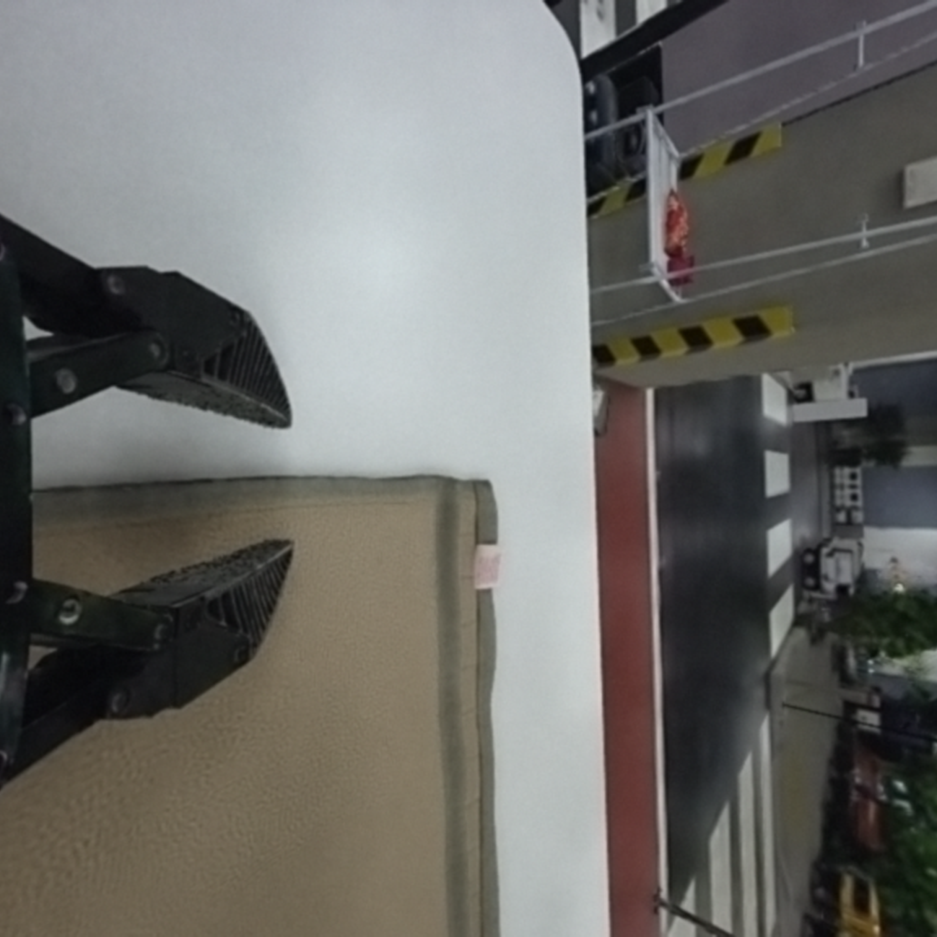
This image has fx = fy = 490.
To line the gripper up with the surface at (373,298), it needs to move 1.6cm right.
The horizontal offset in the image from the tool tip to the surface at (244,18) is 2.6cm left.
The fingertips would draw level with the surface at (244,18) after a forward move of 1.5cm.
The gap from the gripper tips to the surface at (584,337) is around 33.9cm.
